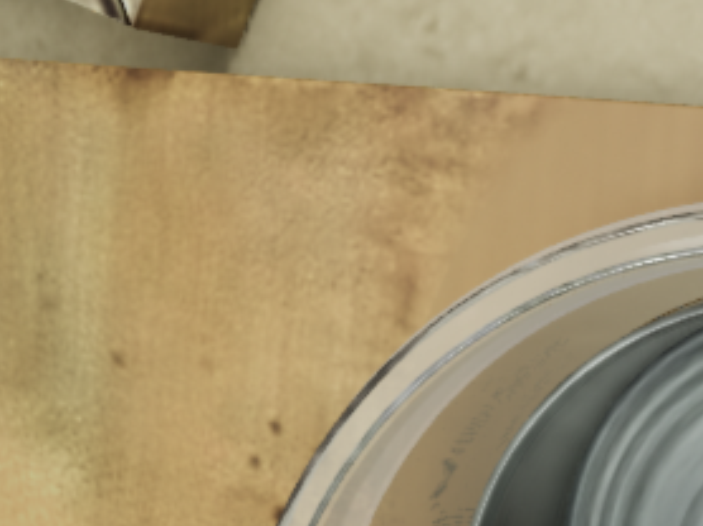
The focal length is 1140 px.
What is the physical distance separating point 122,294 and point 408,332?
2.25 inches

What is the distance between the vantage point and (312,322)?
0.638ft

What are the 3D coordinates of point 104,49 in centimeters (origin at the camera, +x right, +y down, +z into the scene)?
(-5.0, -4.4, 23.8)

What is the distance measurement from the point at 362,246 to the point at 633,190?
4.6cm

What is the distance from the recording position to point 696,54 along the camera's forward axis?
0.603ft

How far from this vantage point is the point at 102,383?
0.708ft

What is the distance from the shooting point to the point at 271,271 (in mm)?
197

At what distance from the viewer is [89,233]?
215mm

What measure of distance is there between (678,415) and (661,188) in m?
0.034

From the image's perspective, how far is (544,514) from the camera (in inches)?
6.23

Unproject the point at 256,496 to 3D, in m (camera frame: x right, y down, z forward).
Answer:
(-0.016, 0.040, 0.201)

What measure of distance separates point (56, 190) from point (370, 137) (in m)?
0.066

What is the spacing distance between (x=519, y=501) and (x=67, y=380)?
0.104m

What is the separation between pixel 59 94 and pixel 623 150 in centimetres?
10.7

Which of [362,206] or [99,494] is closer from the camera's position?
[362,206]

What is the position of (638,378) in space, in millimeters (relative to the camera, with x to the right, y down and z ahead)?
(41, 17, 160)

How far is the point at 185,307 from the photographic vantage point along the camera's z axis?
0.676ft

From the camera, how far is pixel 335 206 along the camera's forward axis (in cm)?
19.1

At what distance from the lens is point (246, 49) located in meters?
0.223
